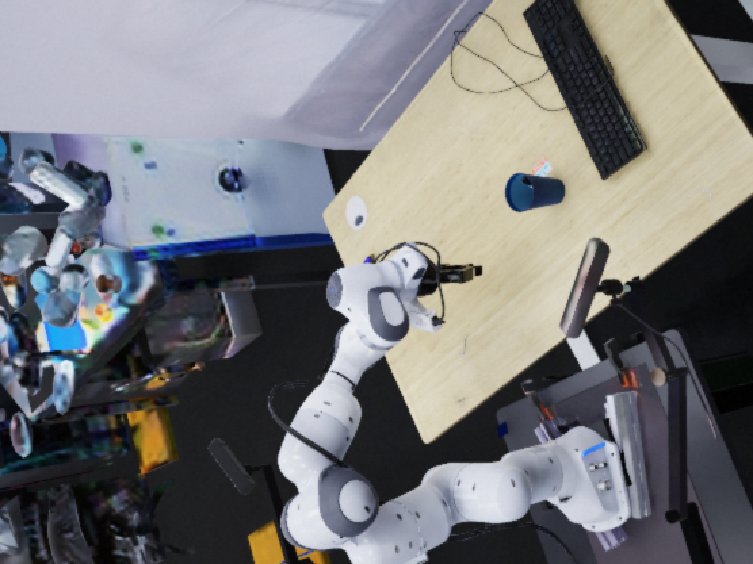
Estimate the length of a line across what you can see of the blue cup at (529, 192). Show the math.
Real size ~ 13.4 cm
Opposite edges: (505, 192), (564, 192)
Size in pixels = 564 - 505 = 59 px
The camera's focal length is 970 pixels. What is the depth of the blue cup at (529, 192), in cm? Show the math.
Distance from the camera = focal length * real size / size in pixels = 970 * 13.4 / 59 = 220.3 cm
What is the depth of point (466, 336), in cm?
246.0
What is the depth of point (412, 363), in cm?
262.9
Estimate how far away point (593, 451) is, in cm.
200.7
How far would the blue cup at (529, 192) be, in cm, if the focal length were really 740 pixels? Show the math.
Distance from the camera = focal length * real size / size in pixels = 740 * 13.4 / 59 = 168.1 cm
